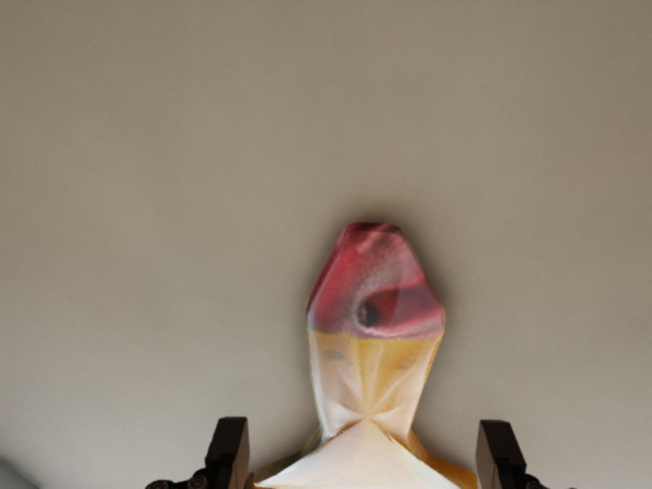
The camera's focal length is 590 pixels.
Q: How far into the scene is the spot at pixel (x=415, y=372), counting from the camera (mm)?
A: 169 mm
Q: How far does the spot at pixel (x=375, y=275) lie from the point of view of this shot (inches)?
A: 5.5 in
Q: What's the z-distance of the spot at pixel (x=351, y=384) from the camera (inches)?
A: 6.9 in
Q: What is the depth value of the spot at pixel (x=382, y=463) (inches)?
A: 8.2 in
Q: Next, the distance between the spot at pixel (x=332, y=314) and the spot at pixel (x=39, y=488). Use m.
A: 0.195 m
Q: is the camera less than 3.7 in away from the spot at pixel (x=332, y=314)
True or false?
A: False
